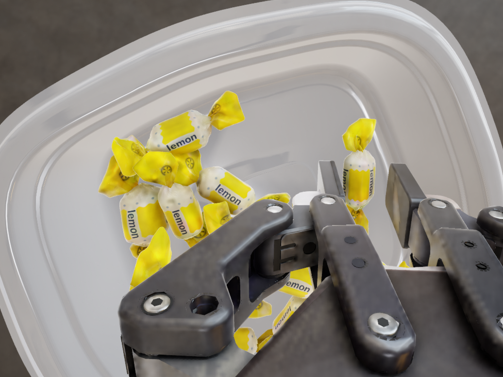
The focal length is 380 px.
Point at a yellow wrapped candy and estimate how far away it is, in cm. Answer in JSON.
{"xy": [171, 133], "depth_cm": 14.9}
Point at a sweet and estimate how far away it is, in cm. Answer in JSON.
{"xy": [356, 138], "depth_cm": 16.9}
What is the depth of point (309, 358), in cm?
7.1
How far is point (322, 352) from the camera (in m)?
0.072
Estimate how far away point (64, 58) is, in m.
0.153
